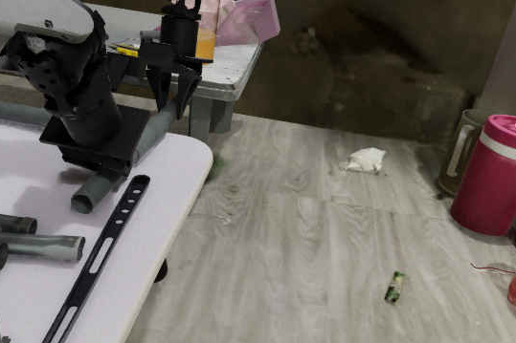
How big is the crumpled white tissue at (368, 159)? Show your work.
Real span ~ 8.6 cm
Opposite edges: (350, 155), (381, 163)
Apparent span = sqrt((381 - 350)**2 + (163 - 155)**2) = 32 px
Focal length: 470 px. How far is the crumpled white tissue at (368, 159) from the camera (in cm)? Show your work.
Depth = focal length * real span / apparent span = 470 * 8.6 / 32 = 126.3 cm
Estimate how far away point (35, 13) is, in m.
0.360
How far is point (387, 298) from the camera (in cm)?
83.1
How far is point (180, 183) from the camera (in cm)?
61.1
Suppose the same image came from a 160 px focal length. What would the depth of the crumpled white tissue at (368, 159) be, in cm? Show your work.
Depth = focal length * real span / apparent span = 160 * 8.6 / 32 = 43.0 cm
